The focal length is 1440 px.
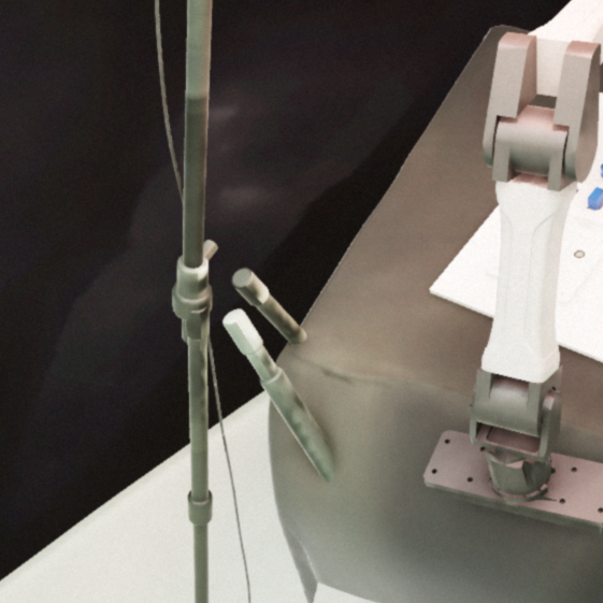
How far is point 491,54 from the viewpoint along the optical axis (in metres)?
1.968

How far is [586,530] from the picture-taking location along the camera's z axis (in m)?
1.465

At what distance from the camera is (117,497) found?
2562 mm

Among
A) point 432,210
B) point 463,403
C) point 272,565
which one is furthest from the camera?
point 272,565

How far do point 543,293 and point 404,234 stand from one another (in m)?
0.446

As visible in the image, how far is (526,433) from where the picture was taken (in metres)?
1.413

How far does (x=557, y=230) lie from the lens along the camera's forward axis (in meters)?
1.349

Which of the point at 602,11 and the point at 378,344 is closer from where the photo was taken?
the point at 602,11

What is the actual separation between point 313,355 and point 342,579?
30.0cm

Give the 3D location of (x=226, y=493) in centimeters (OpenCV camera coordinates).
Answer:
(-13.2, 33.7, 251.3)

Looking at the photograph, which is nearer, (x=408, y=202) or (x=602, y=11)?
(x=602, y=11)

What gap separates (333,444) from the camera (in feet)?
5.421

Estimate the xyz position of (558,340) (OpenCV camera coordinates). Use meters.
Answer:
(0.288, 0.043, 1.613)

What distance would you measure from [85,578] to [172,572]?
15.6 centimetres

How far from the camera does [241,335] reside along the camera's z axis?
5.131ft

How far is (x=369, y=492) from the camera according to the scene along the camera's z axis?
1642 millimetres

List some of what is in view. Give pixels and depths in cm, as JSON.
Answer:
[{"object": "light stand", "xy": [198, 295], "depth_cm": 157.3}]

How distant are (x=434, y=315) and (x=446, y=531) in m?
0.255
